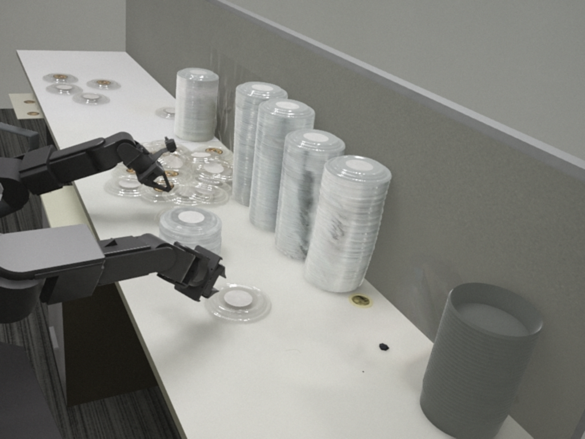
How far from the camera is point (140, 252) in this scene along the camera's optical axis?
1.01 metres

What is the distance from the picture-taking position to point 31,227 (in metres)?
2.97

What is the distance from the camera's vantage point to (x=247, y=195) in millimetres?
1793

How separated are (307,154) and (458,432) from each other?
71.3cm

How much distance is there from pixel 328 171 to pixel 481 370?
55.2cm

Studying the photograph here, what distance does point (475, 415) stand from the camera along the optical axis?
3.396 feet

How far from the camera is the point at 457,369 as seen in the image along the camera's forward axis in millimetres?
1018

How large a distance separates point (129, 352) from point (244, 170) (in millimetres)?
748

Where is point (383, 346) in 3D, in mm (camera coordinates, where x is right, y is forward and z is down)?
(195, 1272, 274)

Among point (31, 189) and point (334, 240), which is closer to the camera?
point (334, 240)

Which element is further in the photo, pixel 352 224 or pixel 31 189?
pixel 31 189

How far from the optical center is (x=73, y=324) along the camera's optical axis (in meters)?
1.83

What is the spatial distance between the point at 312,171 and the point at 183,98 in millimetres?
914

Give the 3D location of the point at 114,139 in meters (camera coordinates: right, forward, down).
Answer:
(-0.457, 1.514, -0.206)

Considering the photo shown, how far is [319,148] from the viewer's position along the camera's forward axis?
1446 millimetres

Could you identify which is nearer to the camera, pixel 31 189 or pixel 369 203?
pixel 369 203

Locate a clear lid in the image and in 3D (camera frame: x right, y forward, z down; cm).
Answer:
[231,308], at (-13.5, 130.7, 19.7)

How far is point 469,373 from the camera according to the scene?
100.5 cm
